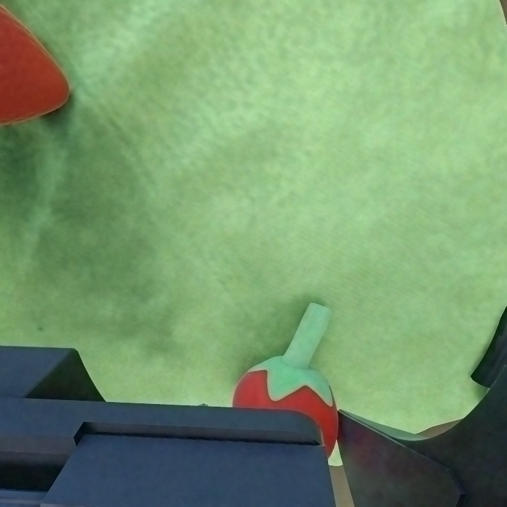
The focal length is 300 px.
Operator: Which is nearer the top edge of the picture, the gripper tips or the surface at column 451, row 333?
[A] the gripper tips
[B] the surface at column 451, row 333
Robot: B
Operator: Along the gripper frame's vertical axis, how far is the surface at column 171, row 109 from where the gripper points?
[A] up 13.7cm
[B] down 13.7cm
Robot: A
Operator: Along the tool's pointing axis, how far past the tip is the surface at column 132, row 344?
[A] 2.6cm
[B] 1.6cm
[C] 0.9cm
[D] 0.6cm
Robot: A
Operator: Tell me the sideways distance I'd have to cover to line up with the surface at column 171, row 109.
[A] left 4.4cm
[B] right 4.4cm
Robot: A
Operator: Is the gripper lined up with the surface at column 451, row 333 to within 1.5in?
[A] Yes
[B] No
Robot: B
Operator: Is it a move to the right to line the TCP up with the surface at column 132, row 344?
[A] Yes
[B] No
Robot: B
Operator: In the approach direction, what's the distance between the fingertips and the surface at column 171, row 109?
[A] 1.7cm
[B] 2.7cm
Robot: B
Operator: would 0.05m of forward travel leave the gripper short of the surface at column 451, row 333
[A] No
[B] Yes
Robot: A
